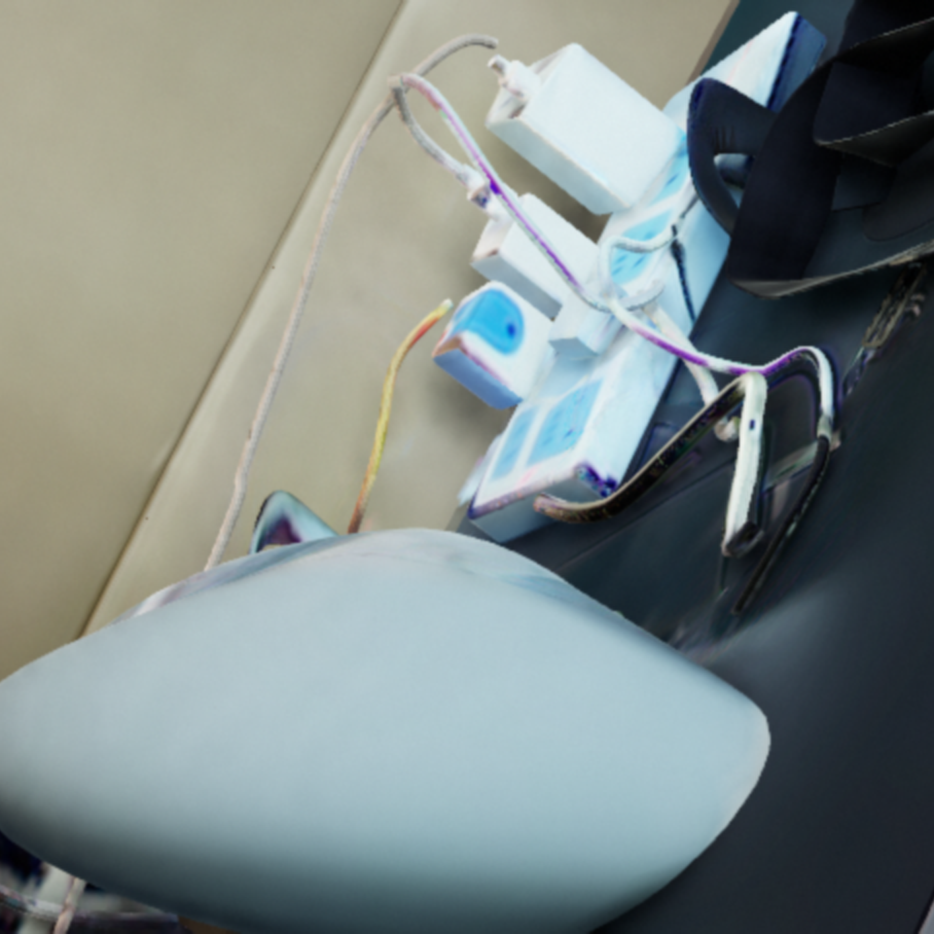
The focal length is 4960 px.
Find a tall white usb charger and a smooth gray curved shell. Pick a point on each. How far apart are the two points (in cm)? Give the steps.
Tall white usb charger: pixel (608, 158), depth ~ 195.0 cm
Smooth gray curved shell: pixel (135, 759), depth ~ 168.3 cm
Difference in the image plane ~ 27.5 cm
Depth difference = 195.0 - 168.3 = 26.7 cm
Total distance = sqrt(difference in the image plane**2 + depth difference**2) = sqrt(27.5**2 + 26.7**2) = 38.3 cm
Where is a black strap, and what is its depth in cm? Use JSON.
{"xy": [874, 94], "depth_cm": 184.9}
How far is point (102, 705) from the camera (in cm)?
169.5
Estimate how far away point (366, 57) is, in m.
1.98
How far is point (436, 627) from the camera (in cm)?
169.1
